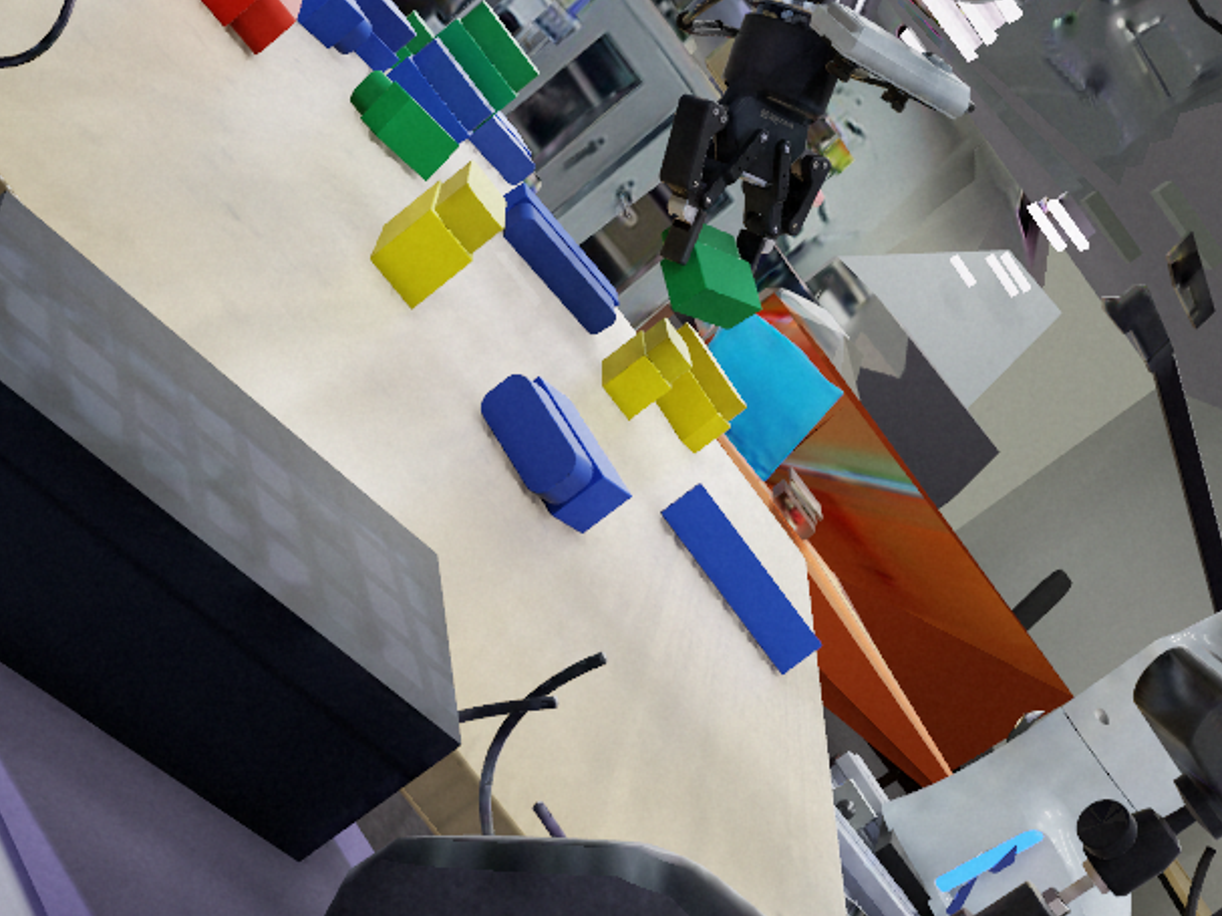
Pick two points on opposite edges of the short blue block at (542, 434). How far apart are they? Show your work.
Physical size: about 8.3 cm
Edge pixels: (506, 378), (598, 521)
Size in pixels = sqrt((598 - 506)^2 + (521 - 378)^2) = 170 px
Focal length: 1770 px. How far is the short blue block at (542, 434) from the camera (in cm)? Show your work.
Depth = focal length * physical size / size in pixels = 1770 * 8.3 / 170 = 86.4 cm
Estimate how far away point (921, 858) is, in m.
1.17
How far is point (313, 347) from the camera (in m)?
0.66
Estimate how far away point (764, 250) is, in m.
1.24
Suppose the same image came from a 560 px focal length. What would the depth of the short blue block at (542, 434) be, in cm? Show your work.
Depth = focal length * physical size / size in pixels = 560 * 8.3 / 170 = 27.3 cm
